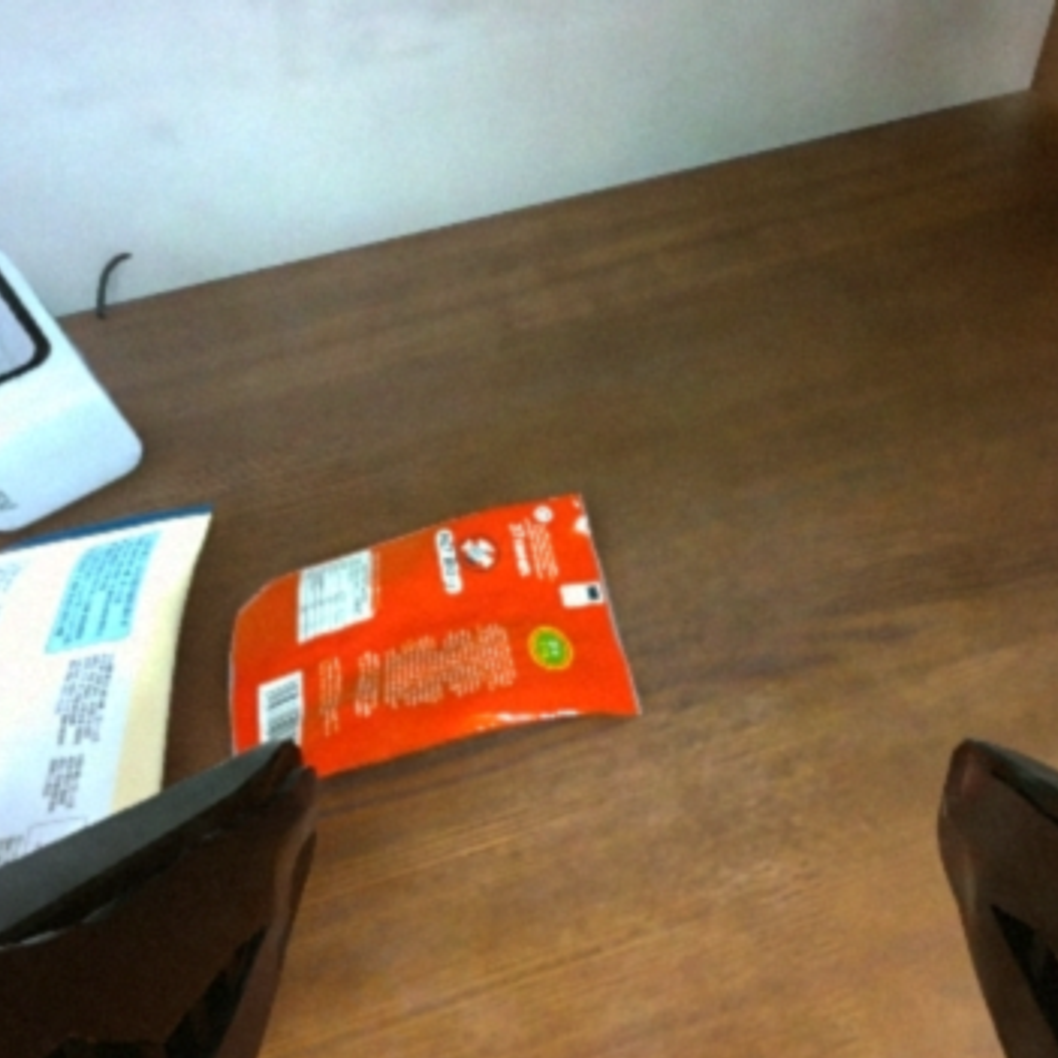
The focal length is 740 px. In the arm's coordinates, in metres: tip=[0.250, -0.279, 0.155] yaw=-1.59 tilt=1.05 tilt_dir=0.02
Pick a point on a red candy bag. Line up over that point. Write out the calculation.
Red candy bag: at (471, 610)
Spot straight below the gripper: (666, 1003)
Gap right in the picture ≈ -0.076 m
Gap up in the picture ≈ 0.141 m
Picture right, in the arm's axes = (cos(yaw), sin(yaw)) = (cos(-1.59), sin(-1.59)) = (-0.019, -1.000)
Picture up, in the arm's axes = (-sin(yaw), cos(yaw)) = (1.000, -0.019)
Move = gap right · picture right + gap up · picture up = -0.076 · (-0.019, -1.000) + 0.141 · (1.000, -0.019) = (0.142, 0.073) m
Goal = tip + move = (0.250, -0.279) + (0.142, 0.073) = (0.392, -0.206) m
Length of the move = √(0.142² + 0.073²) = 0.160 m
Lined up already (within 0.02 m)? 0.160 ≥ 0.02, so no
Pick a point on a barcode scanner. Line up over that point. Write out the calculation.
Barcode scanner: at (4, 450)
Spot straight below the gripper: (666, 1003)
Gap right in the picture ≈ -0.310 m
Gap up in the picture ≈ 0.228 m
Picture right, in the arm's axes = (cos(yaw), sin(yaw)) = (cos(-1.59), sin(-1.59)) = (-0.019, -1.000)
Picture up, in the arm's axes = (-sin(yaw), cos(yaw)) = (1.000, -0.019)
Move = gap right · picture right + gap up · picture up = -0.310 · (-0.019, -1.000) + 0.228 · (1.000, -0.019) = (0.234, 0.306) m
Goal = tip + move = (0.250, -0.279) + (0.234, 0.306) = (0.484, 0.027) m
Length of the move = √(0.234² + 0.306²) = 0.385 m
Lined up already (within 0.02 m)? 0.385 ≥ 0.02, so no
